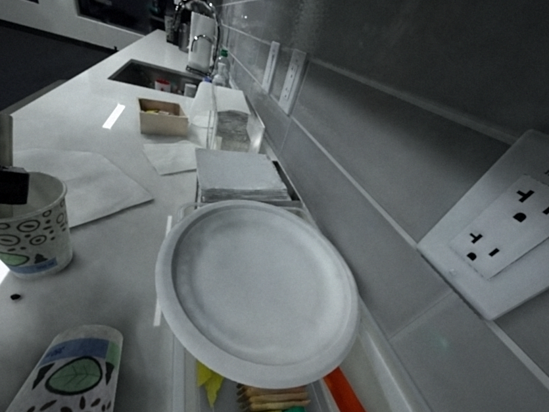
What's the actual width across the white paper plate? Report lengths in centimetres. 20.7 centimeters.
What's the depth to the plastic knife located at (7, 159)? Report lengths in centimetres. 23.9 centimeters.
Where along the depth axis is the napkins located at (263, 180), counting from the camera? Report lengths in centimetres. 38.4 centimeters.
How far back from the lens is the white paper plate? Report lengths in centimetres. 21.2 centimeters.
